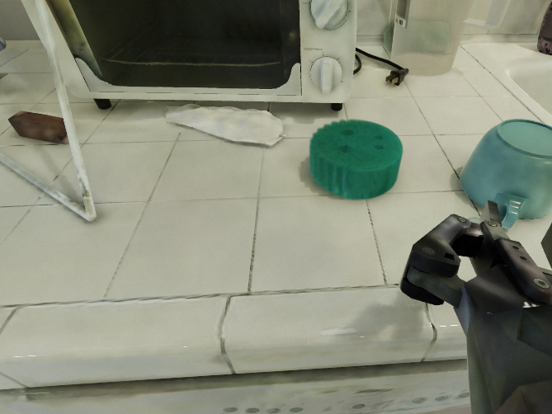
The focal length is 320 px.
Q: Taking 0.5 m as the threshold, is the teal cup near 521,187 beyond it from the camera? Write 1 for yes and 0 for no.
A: 0
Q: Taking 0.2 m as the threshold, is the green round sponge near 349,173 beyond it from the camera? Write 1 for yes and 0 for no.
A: 1
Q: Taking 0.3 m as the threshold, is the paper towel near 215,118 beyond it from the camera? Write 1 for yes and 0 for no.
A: 1
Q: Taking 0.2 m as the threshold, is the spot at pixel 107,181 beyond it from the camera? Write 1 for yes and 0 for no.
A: 1
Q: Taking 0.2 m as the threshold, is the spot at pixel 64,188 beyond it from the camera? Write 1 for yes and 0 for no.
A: 1
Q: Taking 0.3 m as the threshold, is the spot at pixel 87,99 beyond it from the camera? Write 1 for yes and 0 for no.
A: 1
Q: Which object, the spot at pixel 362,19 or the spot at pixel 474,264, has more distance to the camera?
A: The more distant is the spot at pixel 362,19.
